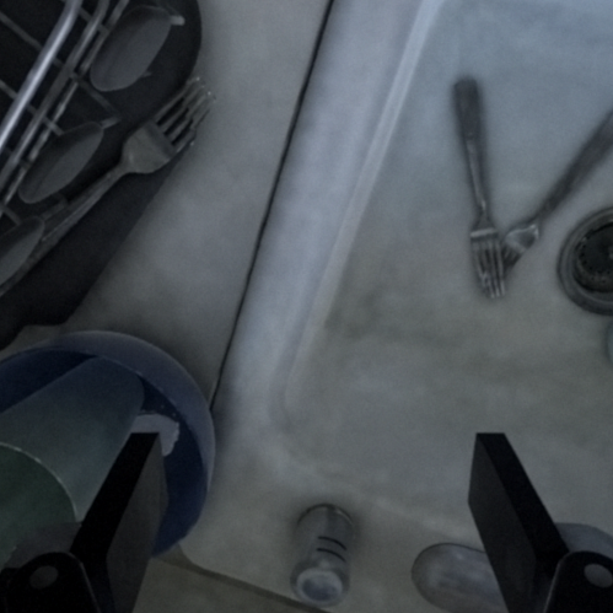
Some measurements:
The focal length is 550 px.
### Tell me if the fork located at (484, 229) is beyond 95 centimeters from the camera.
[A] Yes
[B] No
B

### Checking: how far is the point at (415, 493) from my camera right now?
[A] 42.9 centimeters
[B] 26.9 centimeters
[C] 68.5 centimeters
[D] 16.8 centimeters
A

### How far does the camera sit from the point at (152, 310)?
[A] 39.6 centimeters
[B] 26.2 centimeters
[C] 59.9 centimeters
A

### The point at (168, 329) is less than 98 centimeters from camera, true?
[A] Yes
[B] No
A

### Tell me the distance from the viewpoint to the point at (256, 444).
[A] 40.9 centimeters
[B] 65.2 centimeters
A

